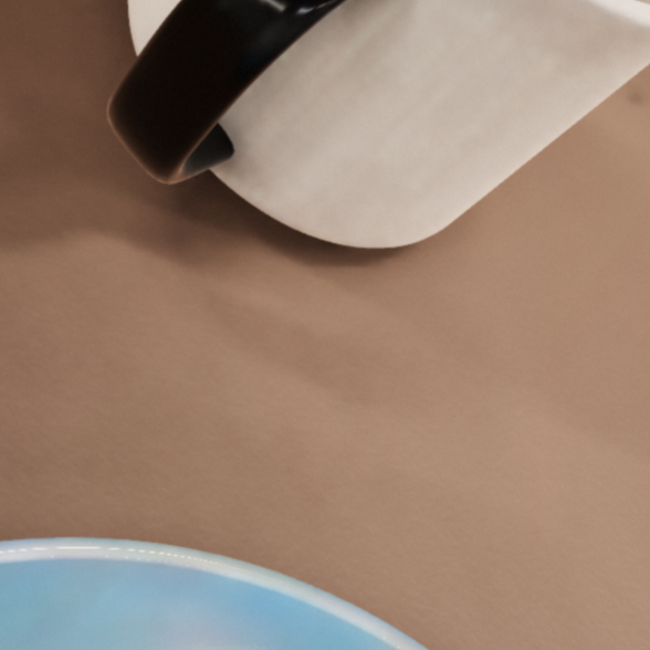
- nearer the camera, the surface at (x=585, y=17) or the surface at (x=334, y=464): the surface at (x=585, y=17)
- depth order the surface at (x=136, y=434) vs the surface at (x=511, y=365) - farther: the surface at (x=511, y=365)
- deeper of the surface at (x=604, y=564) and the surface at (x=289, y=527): the surface at (x=604, y=564)
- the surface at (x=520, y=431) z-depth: 298 mm
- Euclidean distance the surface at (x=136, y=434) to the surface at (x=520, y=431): 92 mm
